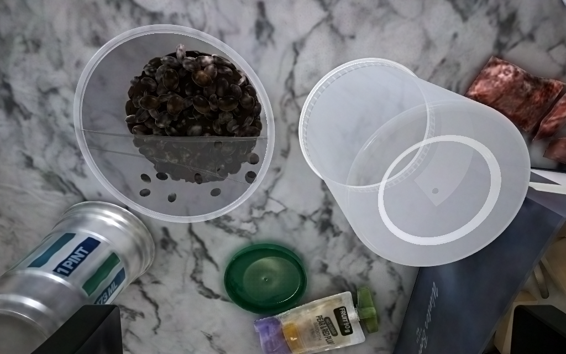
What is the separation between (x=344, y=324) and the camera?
340 mm

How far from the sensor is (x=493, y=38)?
25.0 centimetres

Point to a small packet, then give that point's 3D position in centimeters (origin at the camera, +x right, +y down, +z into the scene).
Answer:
(326, 313), at (4.6, 14.3, 32.6)

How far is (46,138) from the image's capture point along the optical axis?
27.8 centimetres

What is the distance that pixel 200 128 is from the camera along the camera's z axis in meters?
0.184

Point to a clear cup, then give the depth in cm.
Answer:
(455, 156), 14.2 cm

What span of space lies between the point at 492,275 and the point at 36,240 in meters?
0.409

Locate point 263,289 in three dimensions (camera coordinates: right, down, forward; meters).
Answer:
(-0.021, 0.121, 0.335)

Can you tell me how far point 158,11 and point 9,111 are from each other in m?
0.160

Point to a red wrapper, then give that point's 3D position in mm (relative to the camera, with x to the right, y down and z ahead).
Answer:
(527,99), at (201, -64, 256)

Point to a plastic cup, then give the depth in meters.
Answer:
[186, 157], 0.161 meters

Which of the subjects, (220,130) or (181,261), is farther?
(181,261)

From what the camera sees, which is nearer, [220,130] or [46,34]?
[220,130]

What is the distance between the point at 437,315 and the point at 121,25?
36.3 centimetres

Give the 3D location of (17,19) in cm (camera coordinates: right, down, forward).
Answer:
(-20.8, -12.4, 24.4)

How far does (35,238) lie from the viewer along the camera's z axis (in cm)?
31.6

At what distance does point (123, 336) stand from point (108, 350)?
0.369 meters

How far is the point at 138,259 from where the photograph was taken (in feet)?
0.971

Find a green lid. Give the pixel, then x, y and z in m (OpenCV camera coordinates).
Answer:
[277, 291], at (-0.006, 0.125, 0.337)

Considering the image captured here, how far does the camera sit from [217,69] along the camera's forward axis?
0.173 meters

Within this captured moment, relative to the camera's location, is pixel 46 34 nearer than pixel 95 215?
Yes

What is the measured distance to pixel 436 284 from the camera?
28.9cm
